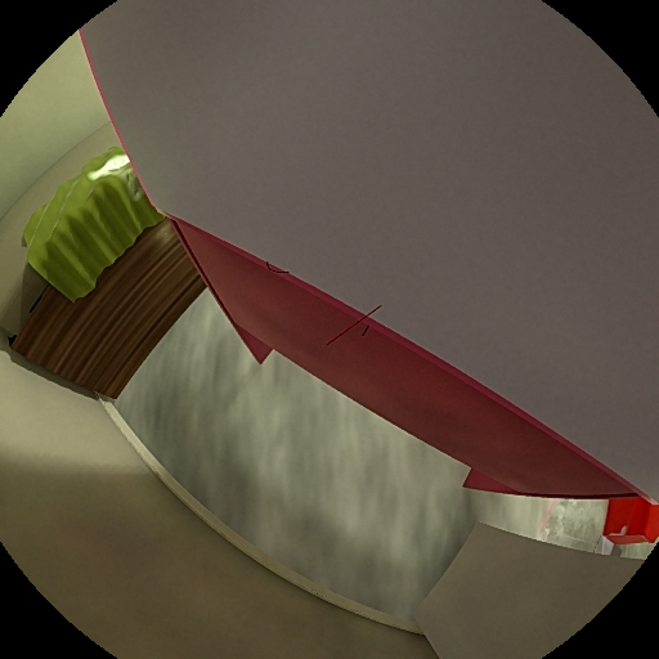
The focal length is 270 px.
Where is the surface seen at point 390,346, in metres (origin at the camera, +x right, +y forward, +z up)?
(0.065, 0.280, -0.018)

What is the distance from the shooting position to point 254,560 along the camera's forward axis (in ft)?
1.919

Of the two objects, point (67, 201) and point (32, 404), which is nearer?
point (32, 404)

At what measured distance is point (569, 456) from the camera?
8.50 inches

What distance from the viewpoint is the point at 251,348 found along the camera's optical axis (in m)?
0.817

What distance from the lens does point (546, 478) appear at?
1.003 ft

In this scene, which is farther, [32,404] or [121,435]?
[121,435]

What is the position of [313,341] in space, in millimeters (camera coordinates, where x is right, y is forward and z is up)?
(-25, 412, -19)

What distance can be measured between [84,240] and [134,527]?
2.417 ft

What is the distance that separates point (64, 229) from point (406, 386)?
0.848 metres

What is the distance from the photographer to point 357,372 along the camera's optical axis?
0.409 metres

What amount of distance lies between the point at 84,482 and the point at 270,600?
53.3 cm

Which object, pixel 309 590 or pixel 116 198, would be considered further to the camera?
pixel 309 590

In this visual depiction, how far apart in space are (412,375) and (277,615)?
658mm

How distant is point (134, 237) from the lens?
636 millimetres

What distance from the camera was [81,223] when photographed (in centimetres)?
45.3

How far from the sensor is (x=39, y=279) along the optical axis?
42.2 centimetres

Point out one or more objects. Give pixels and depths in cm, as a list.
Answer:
- green wavy slab [74, 259]: 48.0 cm
